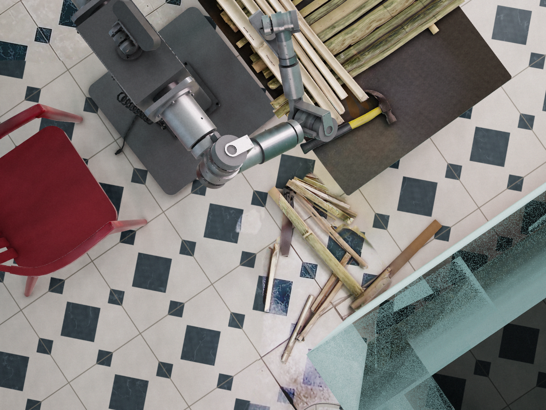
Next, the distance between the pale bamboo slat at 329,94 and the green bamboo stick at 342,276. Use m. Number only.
0.76
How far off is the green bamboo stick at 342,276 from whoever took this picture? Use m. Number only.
4.86
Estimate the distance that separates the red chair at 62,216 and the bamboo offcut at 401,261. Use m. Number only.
1.16
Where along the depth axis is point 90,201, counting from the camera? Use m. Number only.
4.68
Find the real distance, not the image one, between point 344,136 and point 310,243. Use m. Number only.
0.60
